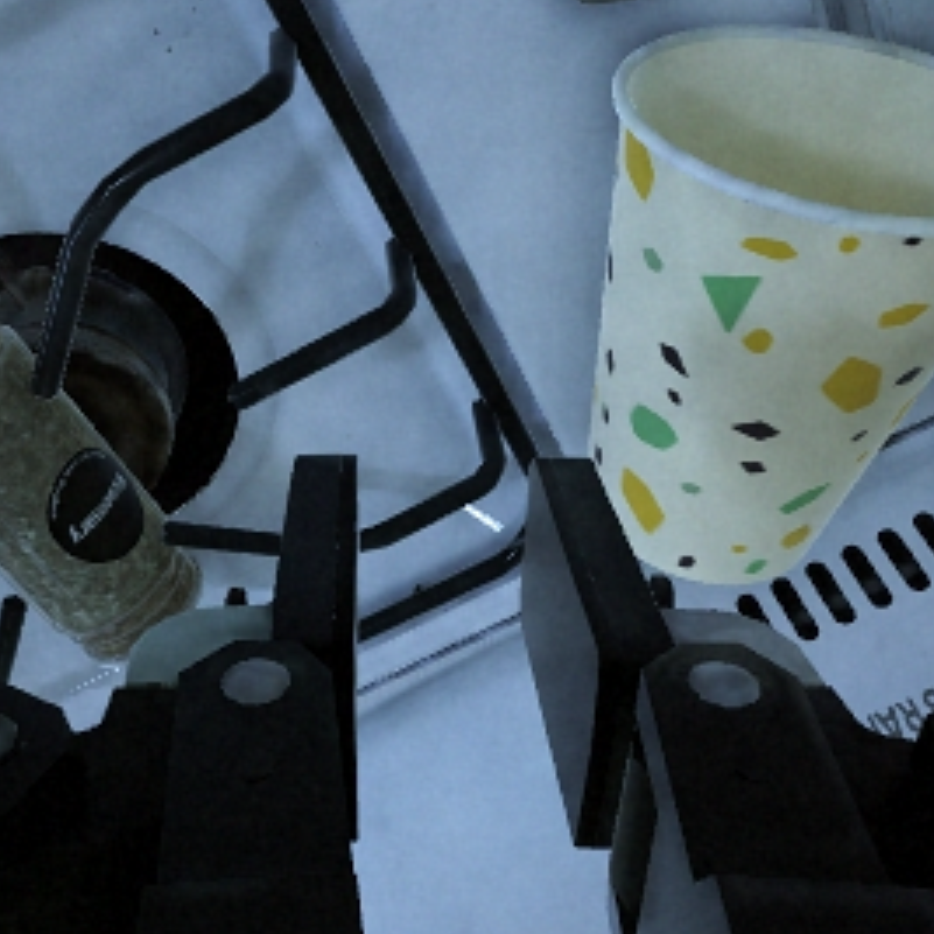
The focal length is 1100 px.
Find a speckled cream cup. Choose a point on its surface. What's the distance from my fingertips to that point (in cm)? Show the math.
Where the fingertips would meet: at (440, 532), depth ≈ 12.5 cm
Speckled cream cup: at (785, 348), depth ≈ 21.5 cm
Forward = object depth − fingertip depth = 21.5 − 12.5 = 9.0 cm
Right of the fingertips ≈ 7.5 cm
Down from the fingertips ≈ -2.9 cm
Total distance = √(forward² + right² + down²) = √(9.0² + 7.5² + (-2.9)²) = 12.1 cm
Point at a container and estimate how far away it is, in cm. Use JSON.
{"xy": [75, 536], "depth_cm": 26.6}
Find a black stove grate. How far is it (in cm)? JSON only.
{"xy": [71, 281], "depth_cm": 23.4}
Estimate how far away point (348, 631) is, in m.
0.09
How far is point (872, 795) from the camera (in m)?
0.08
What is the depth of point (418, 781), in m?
0.33
